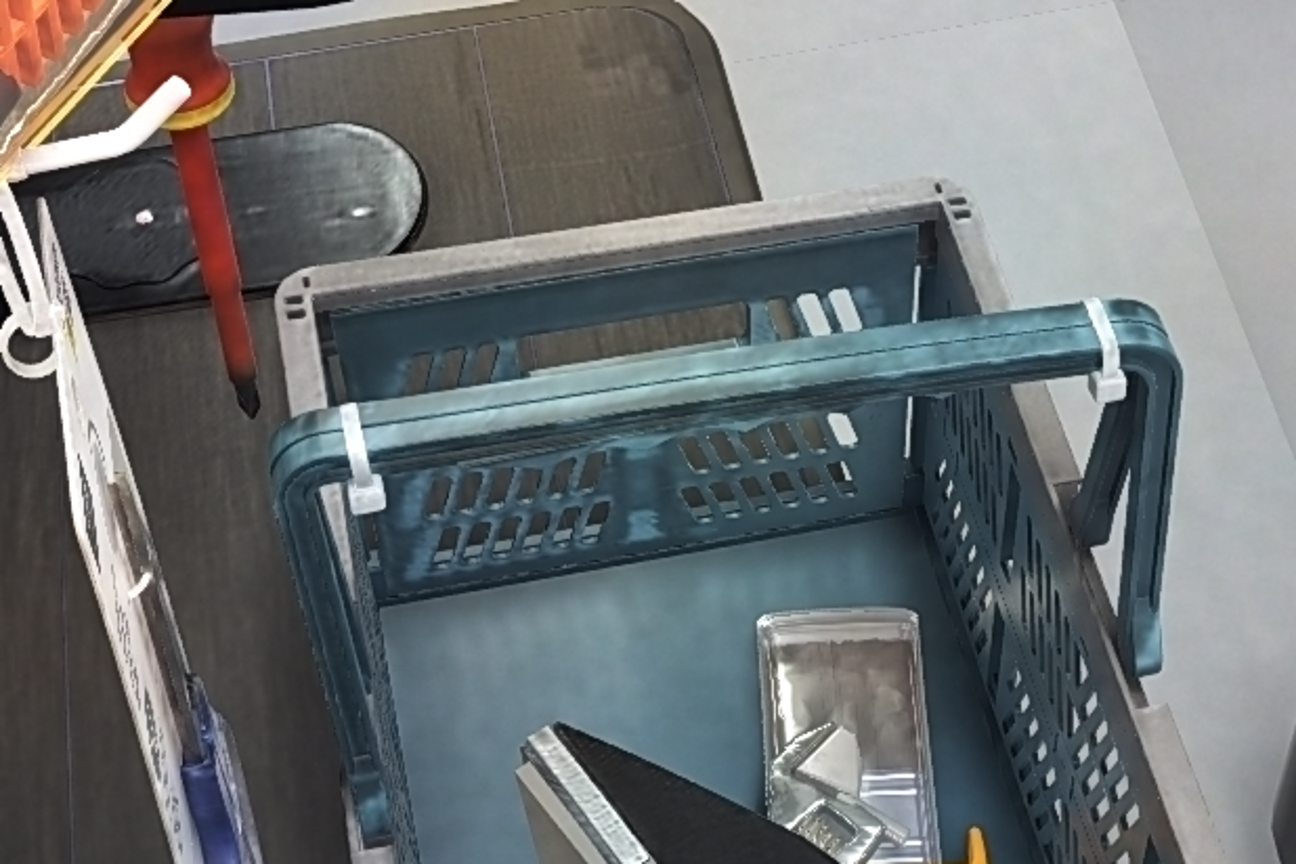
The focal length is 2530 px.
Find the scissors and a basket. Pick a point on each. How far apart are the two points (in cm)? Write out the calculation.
Scissors: at (200, 837), depth ≈ 51.0 cm
Basket: at (663, 646), depth ≈ 79.6 cm
Gap in the image plane ≈ 7.9 cm
Depth gap = 79.6 − 51.0 = 28.6 cm
Distance = √(gap in the image plane² + depth gap²) = √(7.9² + 28.6²) = 29.7 cm
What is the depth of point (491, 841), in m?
0.752
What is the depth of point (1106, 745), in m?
0.647
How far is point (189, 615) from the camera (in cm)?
80.8
